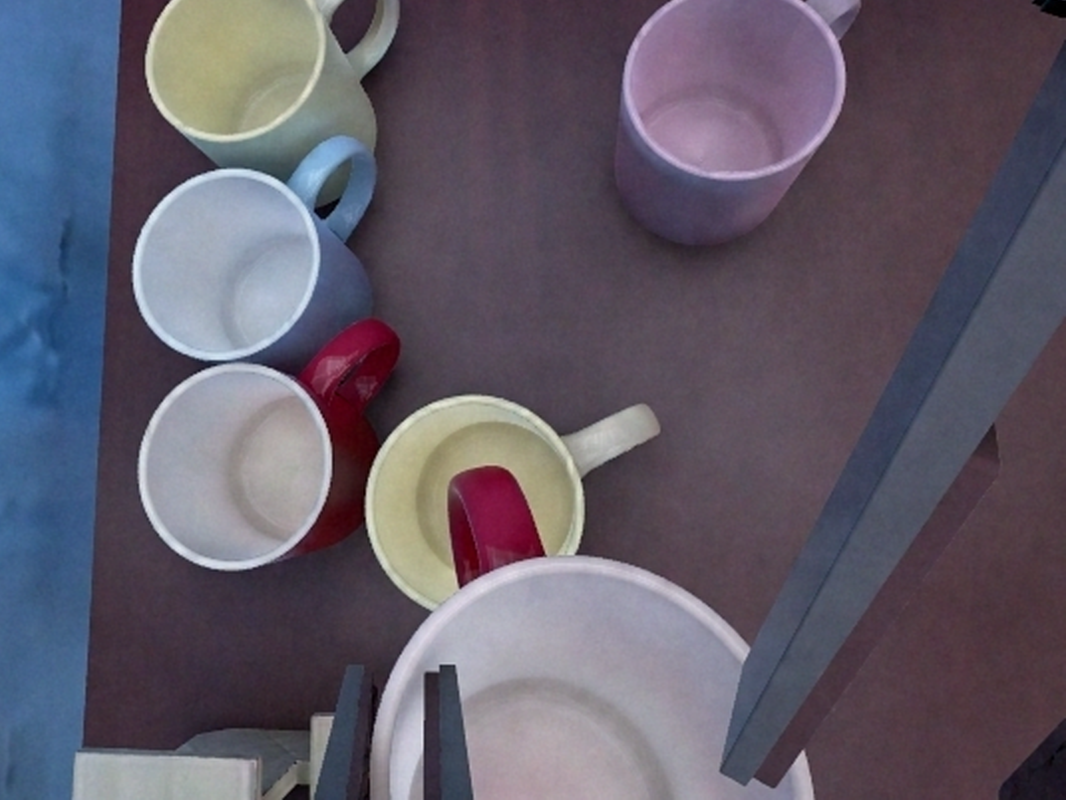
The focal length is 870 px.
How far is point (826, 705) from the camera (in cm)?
10.0
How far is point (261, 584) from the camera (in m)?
0.425
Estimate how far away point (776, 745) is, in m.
0.105
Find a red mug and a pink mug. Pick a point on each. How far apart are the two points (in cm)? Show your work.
Red mug: pixel (249, 502), depth ≈ 42.5 cm
Pink mug: pixel (734, 100), depth ≈ 41.9 cm
Gap in the image plane ≈ 30.7 cm
Depth gap = 42.5 - 41.9 = 0.6 cm
Straight-line distance = √(gap in the image plane² + depth gap²) = √(30.7² + 0.6²) = 30.7 cm
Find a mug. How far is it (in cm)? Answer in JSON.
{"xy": [255, 94], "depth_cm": 46.4}
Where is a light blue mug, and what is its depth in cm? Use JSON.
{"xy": [251, 255], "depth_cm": 44.6}
